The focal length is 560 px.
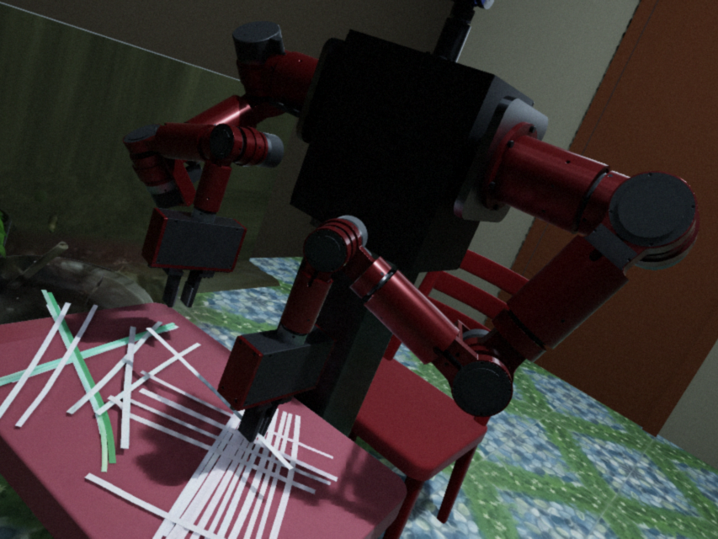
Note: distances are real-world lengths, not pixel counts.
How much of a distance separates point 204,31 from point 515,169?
6.111ft

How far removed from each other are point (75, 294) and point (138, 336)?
926 mm

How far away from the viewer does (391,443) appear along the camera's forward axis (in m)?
1.267

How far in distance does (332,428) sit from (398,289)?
373mm

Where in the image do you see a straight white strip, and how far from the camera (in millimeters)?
(173, 351), 856 millimeters

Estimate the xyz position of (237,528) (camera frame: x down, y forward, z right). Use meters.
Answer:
(0.318, 0.681, -0.149)

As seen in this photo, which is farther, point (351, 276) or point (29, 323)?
point (29, 323)

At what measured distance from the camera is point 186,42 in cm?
221.5

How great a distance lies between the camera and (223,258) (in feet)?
3.079

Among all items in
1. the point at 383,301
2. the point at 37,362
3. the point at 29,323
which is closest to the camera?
the point at 383,301

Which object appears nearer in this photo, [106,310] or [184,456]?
[184,456]

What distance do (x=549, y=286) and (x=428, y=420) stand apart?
0.799 m

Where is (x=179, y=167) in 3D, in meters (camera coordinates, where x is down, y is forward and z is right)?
(-0.194, 1.051, -0.340)

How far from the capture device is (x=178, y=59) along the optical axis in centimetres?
222.0

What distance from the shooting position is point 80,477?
66.5cm

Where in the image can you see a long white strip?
(61, 365)

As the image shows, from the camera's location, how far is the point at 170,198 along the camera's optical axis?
1.080m

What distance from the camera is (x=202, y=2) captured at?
219.0cm

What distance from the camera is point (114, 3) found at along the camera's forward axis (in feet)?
6.364
